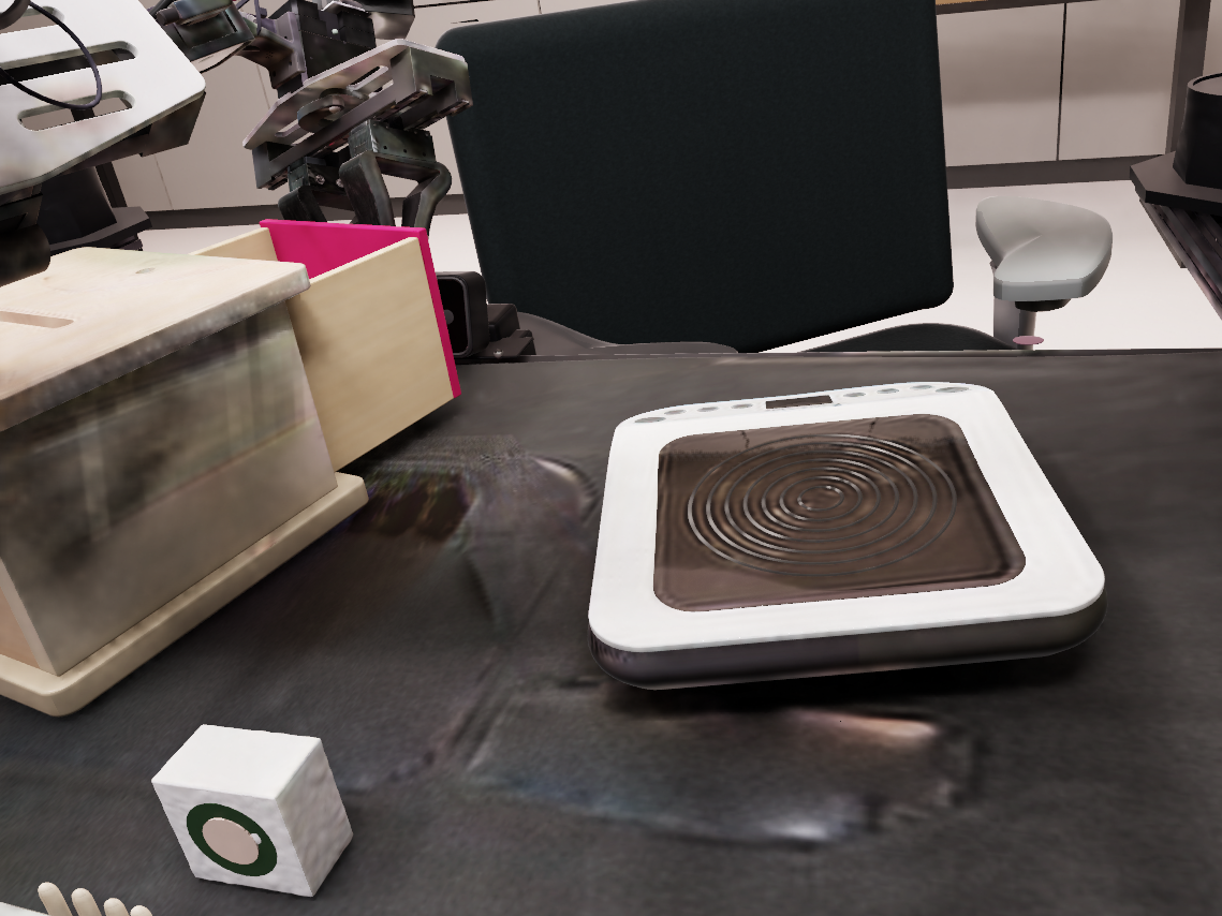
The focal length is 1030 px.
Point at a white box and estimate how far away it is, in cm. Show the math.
Pixel: (253, 817)
Endpoints: (159, 797), (348, 821)
Apparent span = sqrt((348 - 159)^2 + (821 - 797)^2) = 191 px
Real span: about 4.7 cm
Distance = focal length * real span / apparent span = 1030 * 4.7 / 191 = 25.3 cm
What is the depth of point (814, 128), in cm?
103.5
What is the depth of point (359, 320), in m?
0.457
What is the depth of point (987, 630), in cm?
29.0
